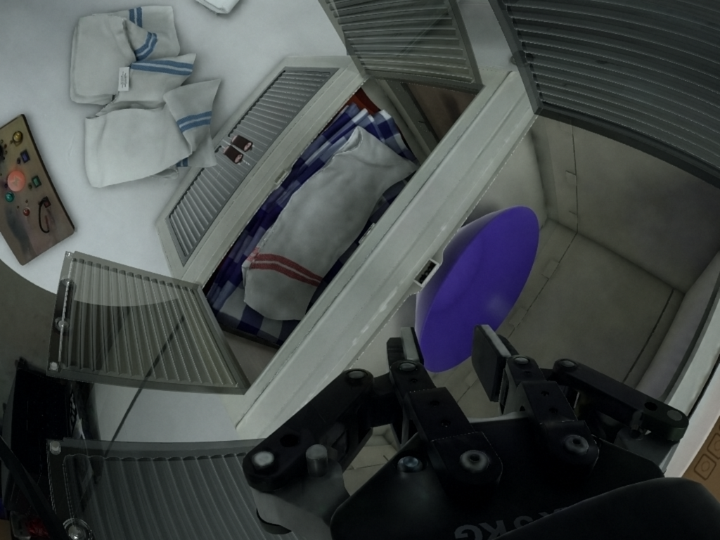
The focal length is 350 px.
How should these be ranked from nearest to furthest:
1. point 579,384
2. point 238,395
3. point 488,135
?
point 579,384, point 488,135, point 238,395

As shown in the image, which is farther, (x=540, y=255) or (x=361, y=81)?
(x=540, y=255)

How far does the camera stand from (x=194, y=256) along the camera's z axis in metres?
0.472

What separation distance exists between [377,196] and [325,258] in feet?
0.444

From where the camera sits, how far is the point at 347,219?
0.546 m

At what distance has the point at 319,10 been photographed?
2.018 feet

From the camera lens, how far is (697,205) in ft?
0.717

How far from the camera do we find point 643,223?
31.7 cm

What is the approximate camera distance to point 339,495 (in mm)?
69

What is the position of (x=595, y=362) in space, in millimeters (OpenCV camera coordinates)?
(321, 126, 385)

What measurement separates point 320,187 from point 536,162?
29.7 centimetres

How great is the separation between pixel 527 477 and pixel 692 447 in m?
0.163

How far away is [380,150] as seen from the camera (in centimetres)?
47.1

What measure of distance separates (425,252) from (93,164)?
608 mm

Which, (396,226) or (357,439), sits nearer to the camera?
(357,439)

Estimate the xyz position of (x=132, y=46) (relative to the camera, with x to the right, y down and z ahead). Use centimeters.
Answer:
(-37.1, -36.4, 39.5)

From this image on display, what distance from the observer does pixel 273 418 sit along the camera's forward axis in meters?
0.278
